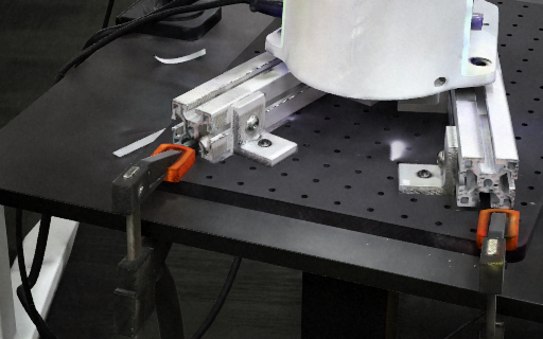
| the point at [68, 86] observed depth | 117.5 cm |
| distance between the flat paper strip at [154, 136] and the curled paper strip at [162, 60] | 14.6 cm |
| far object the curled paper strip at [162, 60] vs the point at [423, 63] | the curled paper strip at [162, 60] |
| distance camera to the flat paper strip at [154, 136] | 109.0 cm |
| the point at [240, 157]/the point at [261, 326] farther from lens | the point at [261, 326] |
